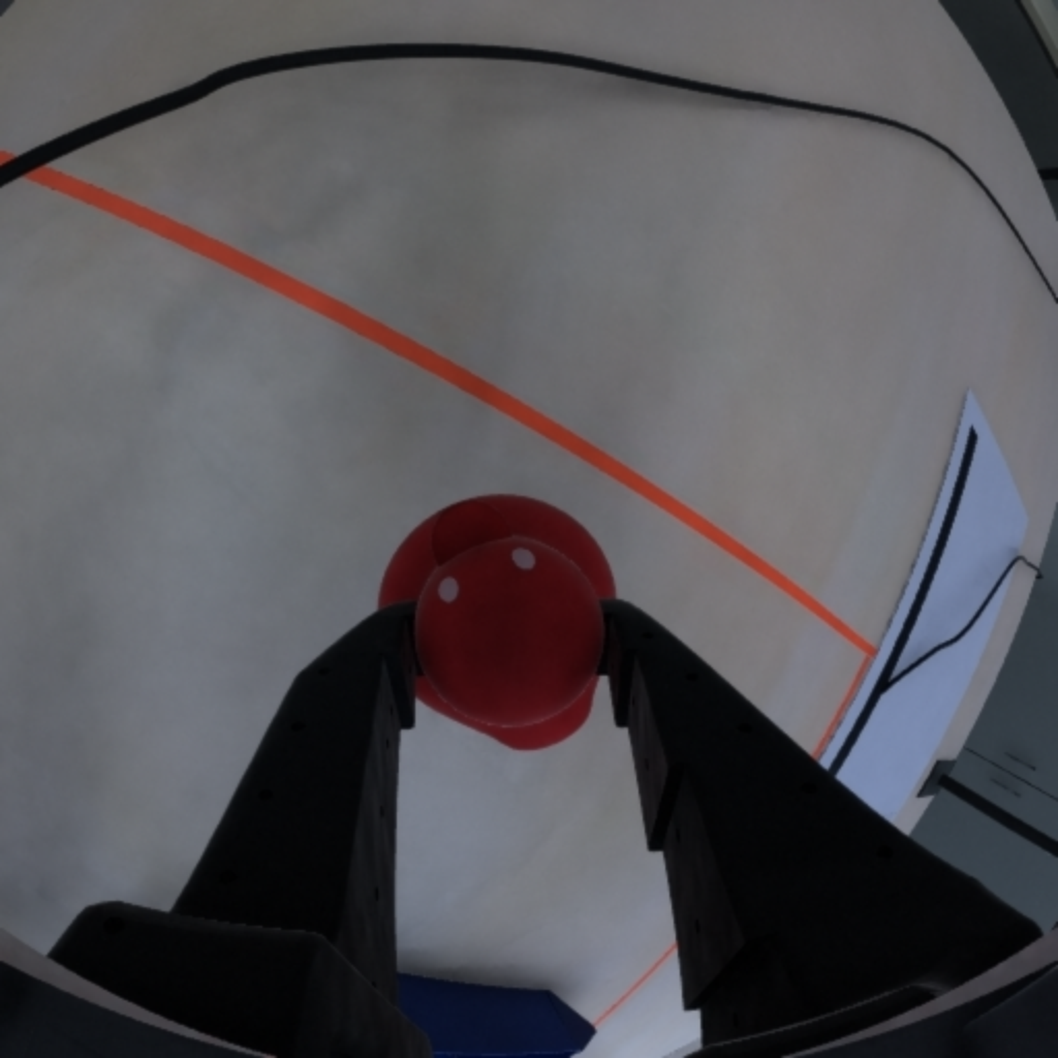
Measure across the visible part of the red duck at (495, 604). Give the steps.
True span ≈ 4.2 cm
Opposite edges: (466, 725), (523, 496)
Span in the image = √((523 − 466)² + (725 − 496)²) = 236 px
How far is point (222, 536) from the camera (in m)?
0.126
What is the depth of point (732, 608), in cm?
19.5
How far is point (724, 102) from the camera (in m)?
0.147
